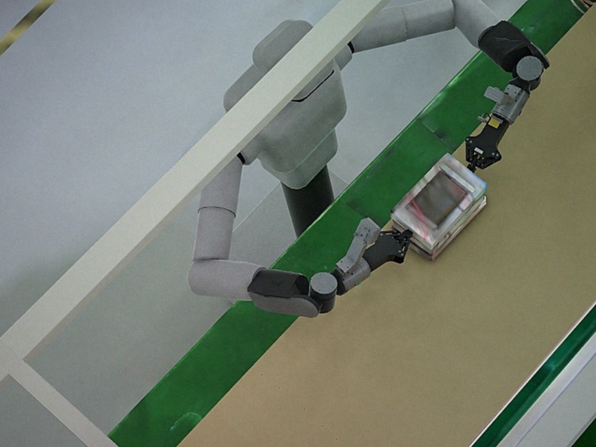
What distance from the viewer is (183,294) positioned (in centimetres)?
474.3

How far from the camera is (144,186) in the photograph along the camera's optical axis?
4938 mm

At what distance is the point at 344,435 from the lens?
325.7 centimetres

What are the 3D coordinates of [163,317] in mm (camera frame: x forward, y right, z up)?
(4717, -424, -296)

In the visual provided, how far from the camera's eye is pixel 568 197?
344.6 centimetres

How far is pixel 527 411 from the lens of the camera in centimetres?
365.0

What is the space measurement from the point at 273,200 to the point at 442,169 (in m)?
1.233

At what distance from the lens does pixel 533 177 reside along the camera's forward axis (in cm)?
347.9

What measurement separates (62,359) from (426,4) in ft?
5.814

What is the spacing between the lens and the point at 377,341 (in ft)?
10.974

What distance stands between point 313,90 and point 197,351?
80.6 centimetres

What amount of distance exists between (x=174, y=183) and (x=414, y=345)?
0.688 metres

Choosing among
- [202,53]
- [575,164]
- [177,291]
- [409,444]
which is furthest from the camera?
[202,53]

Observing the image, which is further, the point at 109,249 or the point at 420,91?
the point at 420,91

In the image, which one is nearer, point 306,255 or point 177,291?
point 306,255

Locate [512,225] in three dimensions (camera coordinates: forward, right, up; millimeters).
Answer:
(3431, 492, -5)

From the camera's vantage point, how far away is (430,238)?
3330 millimetres
